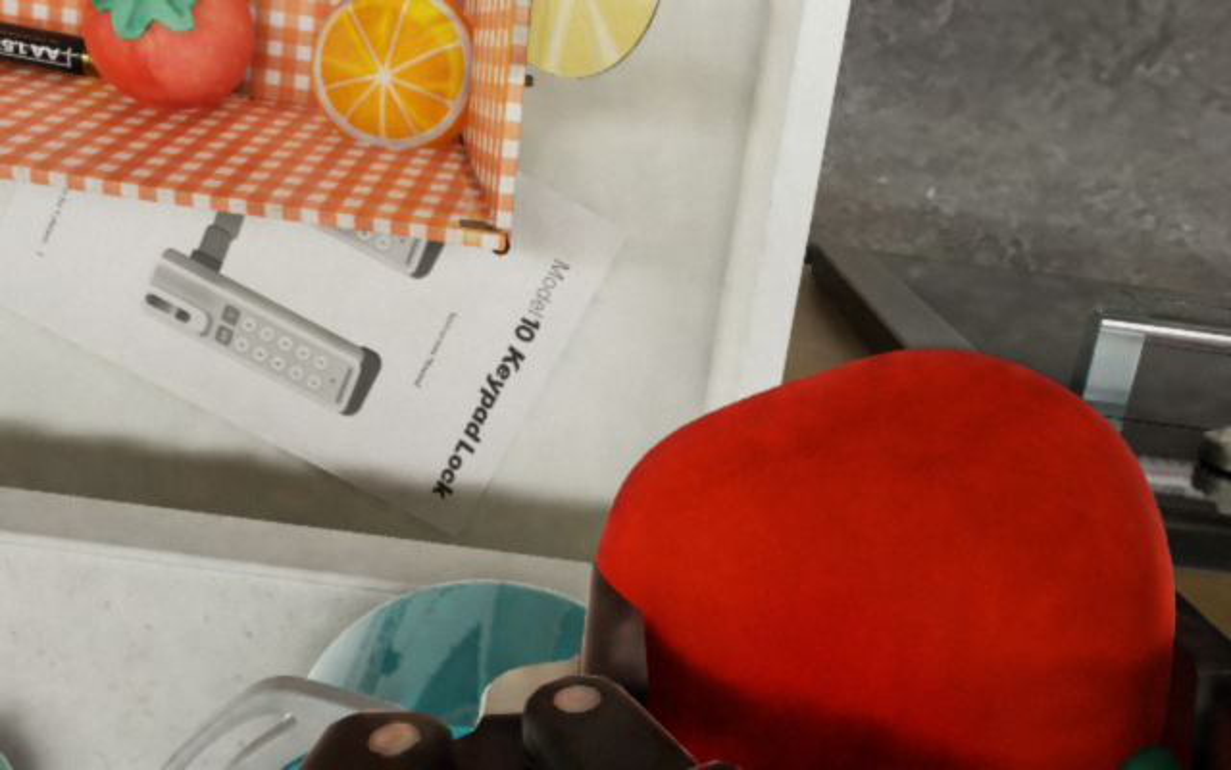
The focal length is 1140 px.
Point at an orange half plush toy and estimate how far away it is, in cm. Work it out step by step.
Position in the image: (377, 81)
Endpoints: (311, 74), (472, 74)
Apparent size = 472 − 311 = 161 px
Real size ≈ 5.5 cm
Depth = focal length × real size ÷ apparent size = 1140 × 5.5 ÷ 161 = 38.9 cm
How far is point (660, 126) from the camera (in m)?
0.430
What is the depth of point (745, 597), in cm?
12.8
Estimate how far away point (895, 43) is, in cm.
110.7
